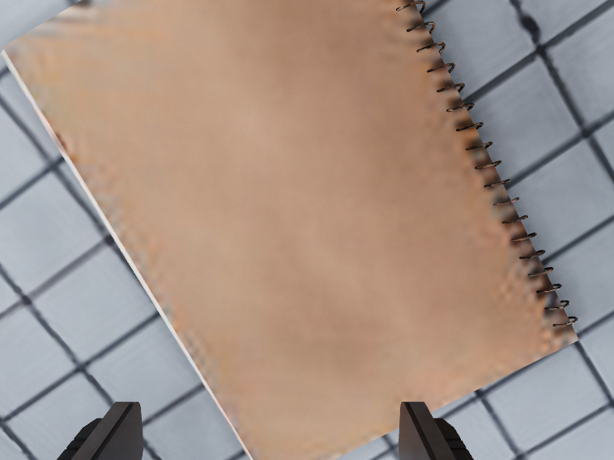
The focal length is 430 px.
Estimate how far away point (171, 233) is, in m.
0.18
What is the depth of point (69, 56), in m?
0.17
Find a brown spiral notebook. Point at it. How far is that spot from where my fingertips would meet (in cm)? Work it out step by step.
Where the fingertips would meet: pixel (271, 416), depth ≈ 14.9 cm
Brown spiral notebook: pixel (235, 216), depth ≈ 17.6 cm
Forward = object depth − fingertip depth = 17.6 − 14.9 = 2.7 cm
Right of the fingertips ≈ -1.6 cm
Down from the fingertips ≈ -7.1 cm
Straight-line distance = √(forward² + right² + down²) = √(2.7² + (-1.6)² + (-7.1)²) = 7.8 cm
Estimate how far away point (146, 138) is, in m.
0.17
